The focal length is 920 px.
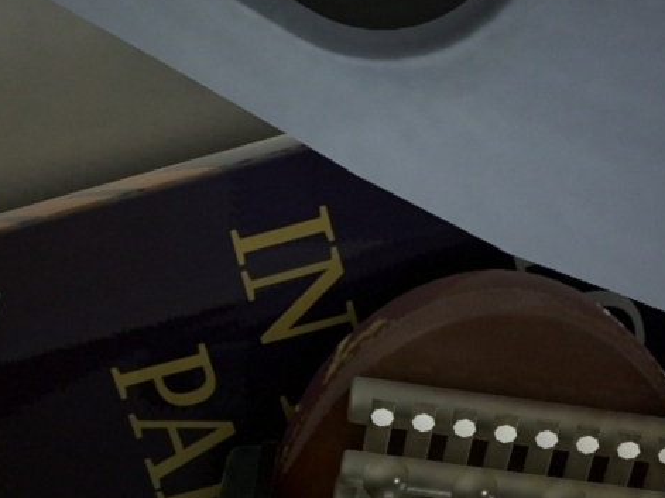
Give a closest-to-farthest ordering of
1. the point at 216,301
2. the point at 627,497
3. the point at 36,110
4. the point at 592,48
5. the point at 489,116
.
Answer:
1. the point at 489,116
2. the point at 592,48
3. the point at 627,497
4. the point at 216,301
5. the point at 36,110

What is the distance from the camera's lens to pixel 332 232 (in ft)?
0.444

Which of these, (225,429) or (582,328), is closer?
(582,328)

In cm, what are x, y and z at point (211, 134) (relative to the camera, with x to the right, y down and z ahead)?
(-2.1, -2.0, 16.1)

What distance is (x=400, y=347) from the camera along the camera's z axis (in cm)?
11.0

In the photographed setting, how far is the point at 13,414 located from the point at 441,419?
7.0cm

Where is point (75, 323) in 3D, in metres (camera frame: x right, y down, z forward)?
(-0.039, 0.011, 0.138)

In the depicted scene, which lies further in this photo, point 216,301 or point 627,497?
point 216,301

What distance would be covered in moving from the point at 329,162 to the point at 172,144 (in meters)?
0.038

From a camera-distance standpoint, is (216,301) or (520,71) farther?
(216,301)

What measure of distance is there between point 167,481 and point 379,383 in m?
0.051

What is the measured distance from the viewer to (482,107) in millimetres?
64

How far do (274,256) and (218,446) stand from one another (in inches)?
1.24

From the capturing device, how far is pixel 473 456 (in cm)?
11.3

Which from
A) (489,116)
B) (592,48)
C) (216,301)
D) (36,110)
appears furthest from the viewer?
(36,110)

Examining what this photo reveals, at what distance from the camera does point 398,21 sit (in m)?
0.151

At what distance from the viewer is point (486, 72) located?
0.310 feet

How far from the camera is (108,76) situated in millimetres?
160

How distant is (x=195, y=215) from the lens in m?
0.137

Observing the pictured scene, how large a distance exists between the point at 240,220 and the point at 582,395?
5.6 centimetres

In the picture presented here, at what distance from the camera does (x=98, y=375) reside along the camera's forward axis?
0.139 metres

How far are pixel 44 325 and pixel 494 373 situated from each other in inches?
2.71

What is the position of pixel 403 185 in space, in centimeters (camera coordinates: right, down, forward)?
(0.2, -0.1, 2.0)
